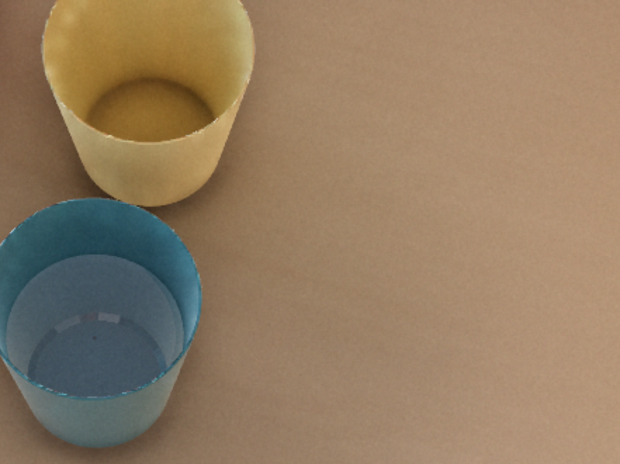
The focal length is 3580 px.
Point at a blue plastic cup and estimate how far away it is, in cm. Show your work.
Position in the image: (79, 312)
Edge pixels: (41, 209), (159, 416)
Span in the image = √((159 - 41)² + (416 - 209)²) = 238 px
Actual span ≈ 8.8 cm
Distance = focal length · actual span / span in the image = 3580 · 8.8 / 238 = 132.4 cm
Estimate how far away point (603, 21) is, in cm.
138.4
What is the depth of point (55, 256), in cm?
128.5
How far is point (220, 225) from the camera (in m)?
1.347
